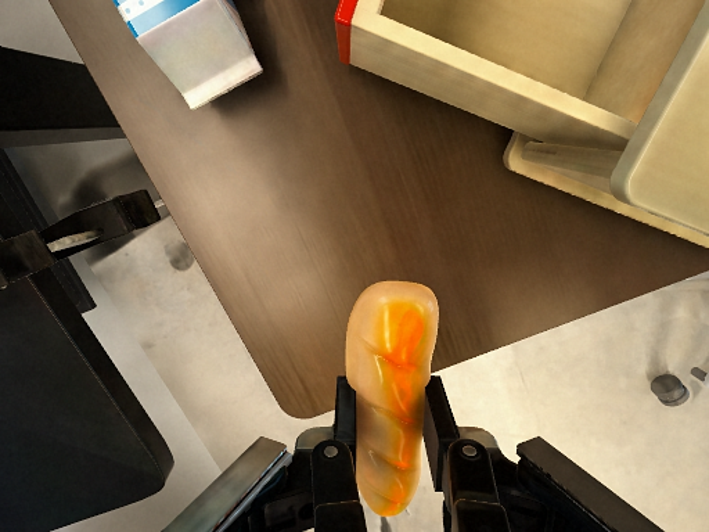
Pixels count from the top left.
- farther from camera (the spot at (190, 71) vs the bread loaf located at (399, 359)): spot at (190, 71)
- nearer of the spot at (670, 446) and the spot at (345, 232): spot at (345, 232)
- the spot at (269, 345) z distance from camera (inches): 10.4
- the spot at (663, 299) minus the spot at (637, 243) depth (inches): 30.7
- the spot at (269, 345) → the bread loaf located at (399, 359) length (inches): 5.2
